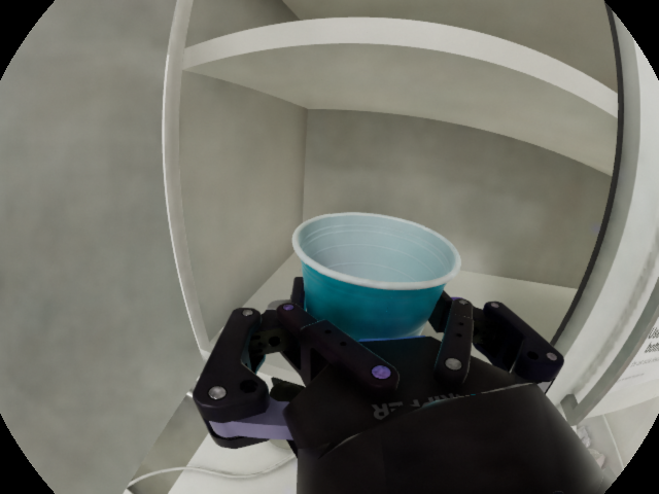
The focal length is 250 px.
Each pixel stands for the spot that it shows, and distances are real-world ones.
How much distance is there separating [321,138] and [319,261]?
1.080ft

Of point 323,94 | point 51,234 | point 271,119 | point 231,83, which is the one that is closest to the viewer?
point 51,234

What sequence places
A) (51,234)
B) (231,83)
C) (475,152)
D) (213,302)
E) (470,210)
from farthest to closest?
1. (470,210)
2. (475,152)
3. (213,302)
4. (231,83)
5. (51,234)

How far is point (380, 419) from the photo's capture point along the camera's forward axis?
0.059 m

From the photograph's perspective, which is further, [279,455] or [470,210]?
[279,455]

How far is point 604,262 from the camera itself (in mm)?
101

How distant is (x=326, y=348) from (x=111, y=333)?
147mm

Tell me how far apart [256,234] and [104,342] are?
9.16 inches

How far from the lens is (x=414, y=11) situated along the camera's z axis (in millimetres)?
229

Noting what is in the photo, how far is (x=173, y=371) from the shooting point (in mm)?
181

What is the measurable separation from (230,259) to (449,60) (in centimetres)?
27.3

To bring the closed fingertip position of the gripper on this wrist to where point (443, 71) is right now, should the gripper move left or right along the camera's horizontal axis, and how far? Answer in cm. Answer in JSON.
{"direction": "right", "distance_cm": 5.6}

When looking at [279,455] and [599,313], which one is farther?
[279,455]

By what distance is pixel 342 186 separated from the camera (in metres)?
0.449

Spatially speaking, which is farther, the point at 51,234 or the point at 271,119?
the point at 271,119

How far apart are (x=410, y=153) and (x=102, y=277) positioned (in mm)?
434

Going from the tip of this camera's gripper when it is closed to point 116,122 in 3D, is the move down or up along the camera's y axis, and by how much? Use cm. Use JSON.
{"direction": "up", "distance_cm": 10.0}

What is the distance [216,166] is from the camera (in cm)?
21.8

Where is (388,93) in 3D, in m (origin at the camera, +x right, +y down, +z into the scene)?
(0.063, -0.165, 0.233)

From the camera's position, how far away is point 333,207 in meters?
0.468

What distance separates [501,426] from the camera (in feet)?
0.093

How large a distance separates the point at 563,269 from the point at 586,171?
0.210 meters

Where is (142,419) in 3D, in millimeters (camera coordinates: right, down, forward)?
(-150, 139, 132)

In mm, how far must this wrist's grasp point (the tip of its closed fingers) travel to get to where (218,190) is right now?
164

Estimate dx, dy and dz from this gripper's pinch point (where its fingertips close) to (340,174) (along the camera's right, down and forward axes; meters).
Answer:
(-0.003, -0.155, 0.269)

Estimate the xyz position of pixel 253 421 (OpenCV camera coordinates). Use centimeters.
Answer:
(-2.3, 5.2, 6.2)

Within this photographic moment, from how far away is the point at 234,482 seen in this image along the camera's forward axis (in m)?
0.399
